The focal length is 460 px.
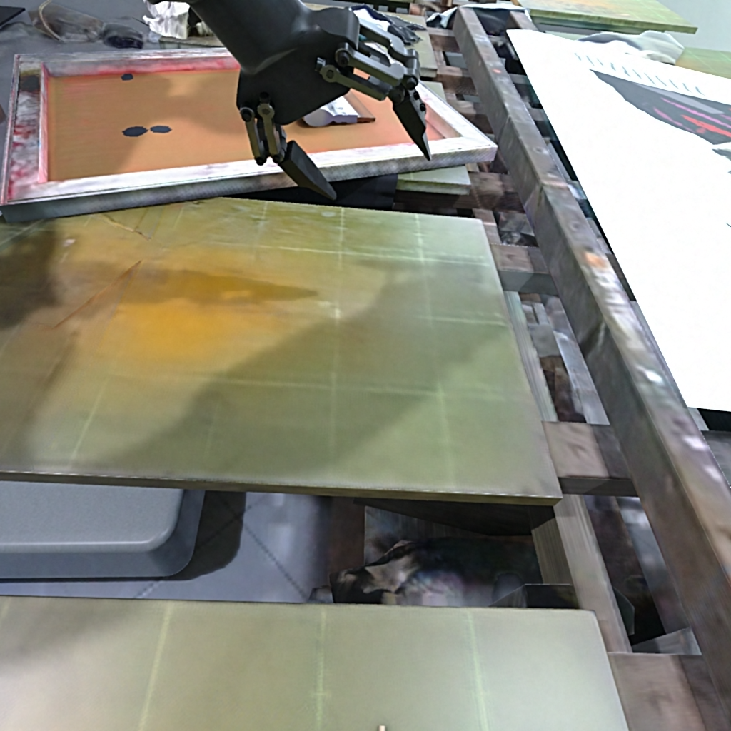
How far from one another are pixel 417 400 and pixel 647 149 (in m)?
0.639

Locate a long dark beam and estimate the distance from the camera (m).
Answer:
(648, 418), 0.398 m

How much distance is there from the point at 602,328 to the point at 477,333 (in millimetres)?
125

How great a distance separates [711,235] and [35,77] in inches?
40.22

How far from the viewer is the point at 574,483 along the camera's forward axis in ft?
1.388

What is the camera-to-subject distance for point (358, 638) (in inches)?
11.94

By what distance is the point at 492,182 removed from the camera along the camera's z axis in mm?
741

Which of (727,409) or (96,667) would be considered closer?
(96,667)

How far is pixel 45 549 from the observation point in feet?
3.036

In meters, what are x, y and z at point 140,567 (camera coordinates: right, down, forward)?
(-0.501, 0.448, 1.019)

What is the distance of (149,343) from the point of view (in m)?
0.441

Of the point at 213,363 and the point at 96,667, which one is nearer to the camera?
the point at 96,667

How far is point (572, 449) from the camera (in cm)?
43.2

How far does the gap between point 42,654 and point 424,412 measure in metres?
0.320

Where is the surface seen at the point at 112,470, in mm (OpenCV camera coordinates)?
(-198, 82, 359)

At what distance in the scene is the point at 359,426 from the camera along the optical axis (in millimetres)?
407

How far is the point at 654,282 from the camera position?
1.653ft

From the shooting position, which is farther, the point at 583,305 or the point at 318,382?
the point at 583,305
